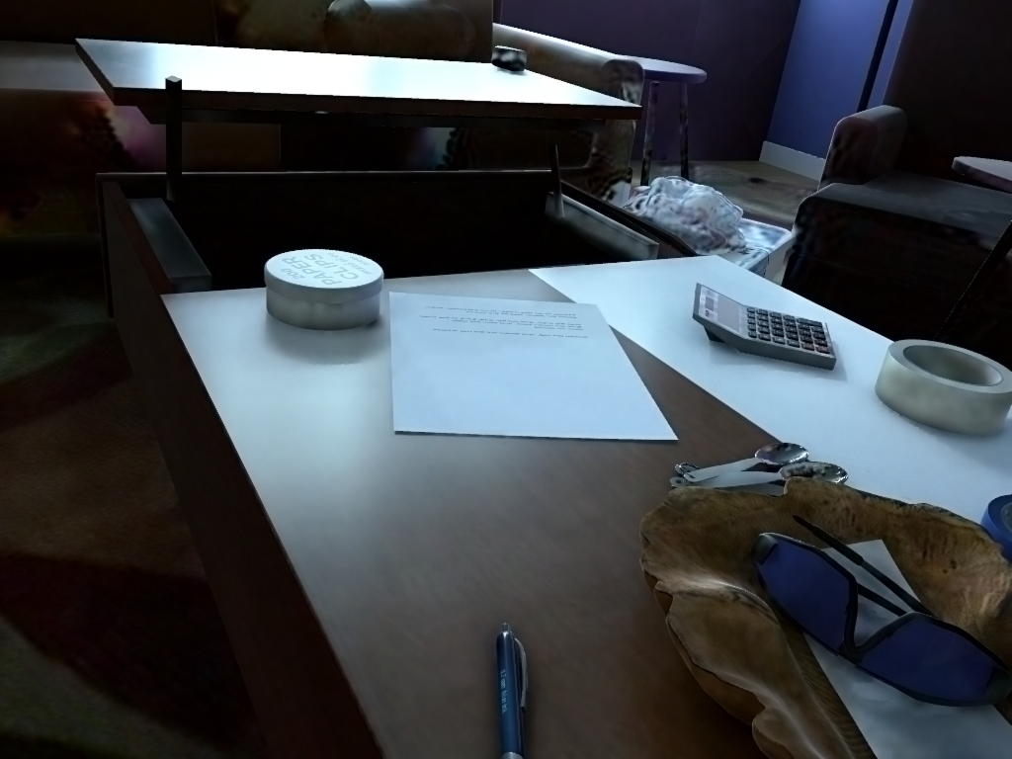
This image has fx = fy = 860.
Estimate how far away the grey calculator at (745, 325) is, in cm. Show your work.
True size ≈ 14.1 cm
Edge pixels: (692, 309), (834, 353)
Size in the image = √((834 − 692)² + (353 − 309)²) = 149 px
Depth = focal length × true size ÷ size in the image = 860 × 14.1 ÷ 149 = 81.4 cm
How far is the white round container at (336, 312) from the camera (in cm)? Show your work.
True size ≈ 10.1 cm
Edge pixels: (266, 307), (379, 311)
Size in the image = √((379 − 266)² + (311 − 307)²) = 113 px
Depth = focal length × true size ÷ size in the image = 860 × 10.1 ÷ 113 = 76.9 cm
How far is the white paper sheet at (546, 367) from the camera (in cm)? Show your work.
True size ≈ 21.5 cm
Edge pixels: (391, 361), (636, 371)
Size in the image = √((636 − 391)² + (371 − 361)²) = 245 px
Depth = focal length × true size ÷ size in the image = 860 × 21.5 ÷ 245 = 75.5 cm
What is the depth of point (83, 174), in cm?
139.9
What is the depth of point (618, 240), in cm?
124.6
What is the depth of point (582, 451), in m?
0.631
